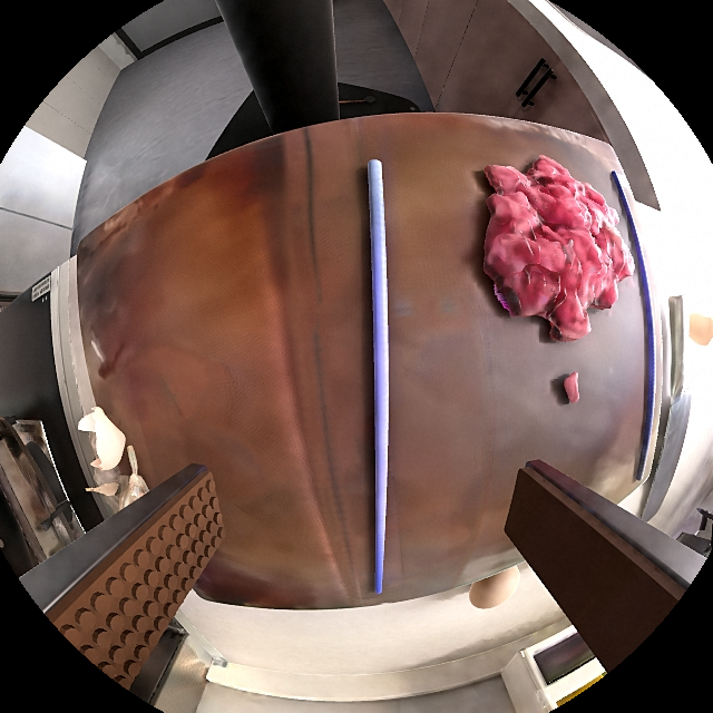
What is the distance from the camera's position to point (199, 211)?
0.123m

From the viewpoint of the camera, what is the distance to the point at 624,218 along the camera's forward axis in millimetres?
124

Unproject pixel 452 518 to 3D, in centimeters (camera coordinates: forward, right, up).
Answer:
(14.1, 5.8, -9.7)

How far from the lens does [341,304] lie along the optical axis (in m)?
0.129

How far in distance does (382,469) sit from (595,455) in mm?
160

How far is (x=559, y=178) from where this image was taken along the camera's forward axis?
0.357ft

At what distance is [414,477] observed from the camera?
0.451 ft

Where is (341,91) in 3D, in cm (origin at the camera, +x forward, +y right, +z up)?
(50.2, -4.0, 70.1)

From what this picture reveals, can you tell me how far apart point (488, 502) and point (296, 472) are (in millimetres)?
115

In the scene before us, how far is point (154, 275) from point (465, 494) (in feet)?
0.718

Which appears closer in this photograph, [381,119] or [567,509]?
[567,509]

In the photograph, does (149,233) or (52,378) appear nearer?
(149,233)

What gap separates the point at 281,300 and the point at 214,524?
0.334 feet

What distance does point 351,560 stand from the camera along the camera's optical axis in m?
0.143

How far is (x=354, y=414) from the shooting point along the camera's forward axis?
13.4 cm

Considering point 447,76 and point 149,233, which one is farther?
point 447,76

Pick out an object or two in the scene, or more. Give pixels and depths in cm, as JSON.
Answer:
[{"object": "blue chopstick", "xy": [380, 256], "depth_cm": 12.1}]

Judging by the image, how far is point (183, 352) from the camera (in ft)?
0.427
